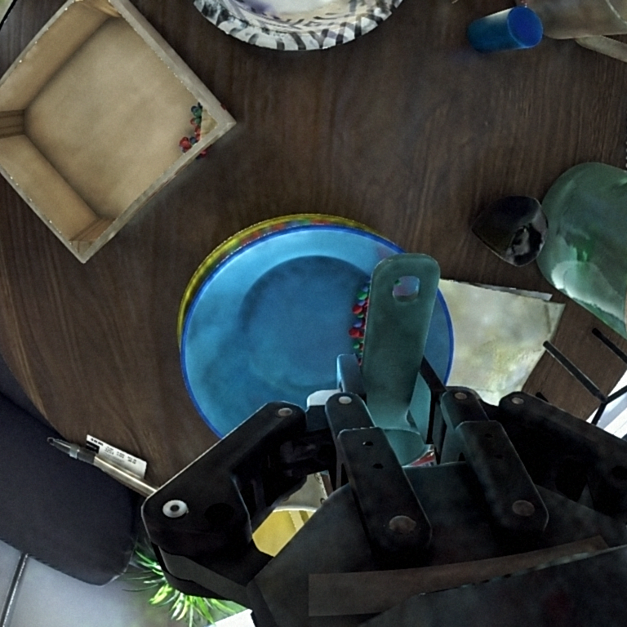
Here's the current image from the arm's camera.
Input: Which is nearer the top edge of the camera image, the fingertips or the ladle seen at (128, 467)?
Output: the fingertips
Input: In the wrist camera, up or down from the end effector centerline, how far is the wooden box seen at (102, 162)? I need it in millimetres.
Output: up by 102 mm
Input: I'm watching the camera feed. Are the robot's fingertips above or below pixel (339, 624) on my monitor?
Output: above
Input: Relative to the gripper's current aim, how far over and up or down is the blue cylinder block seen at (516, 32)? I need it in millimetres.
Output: right by 104 mm, then up by 187 mm
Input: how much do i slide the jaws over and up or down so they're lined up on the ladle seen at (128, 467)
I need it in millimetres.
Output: left by 230 mm, then down by 210 mm
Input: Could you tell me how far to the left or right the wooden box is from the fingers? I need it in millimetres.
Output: left by 182 mm
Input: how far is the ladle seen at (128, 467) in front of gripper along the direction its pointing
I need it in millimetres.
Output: around 184 mm
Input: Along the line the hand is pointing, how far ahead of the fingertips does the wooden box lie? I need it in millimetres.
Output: around 135 mm
